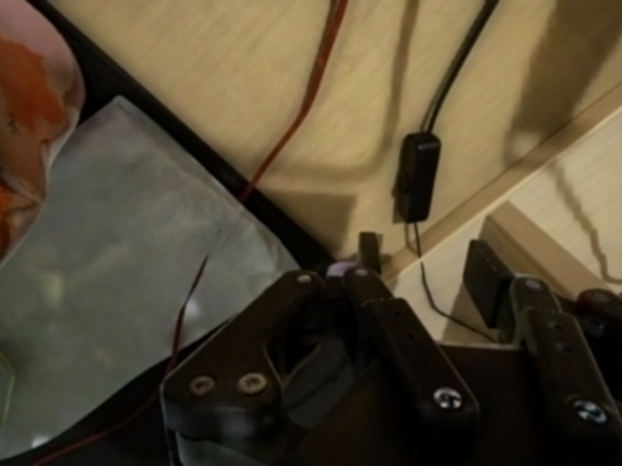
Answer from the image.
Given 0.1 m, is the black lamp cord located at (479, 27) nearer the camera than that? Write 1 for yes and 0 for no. 0
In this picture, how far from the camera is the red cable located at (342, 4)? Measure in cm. Roughly 15.2 cm
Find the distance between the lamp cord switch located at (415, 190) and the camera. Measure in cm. Roughly 21.9 cm
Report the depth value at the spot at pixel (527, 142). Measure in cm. Roughly 24.1 cm
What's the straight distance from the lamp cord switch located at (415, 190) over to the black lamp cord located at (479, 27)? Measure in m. Roughly 0.090 m
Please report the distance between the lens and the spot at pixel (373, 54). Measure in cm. Roughly 18.6 cm
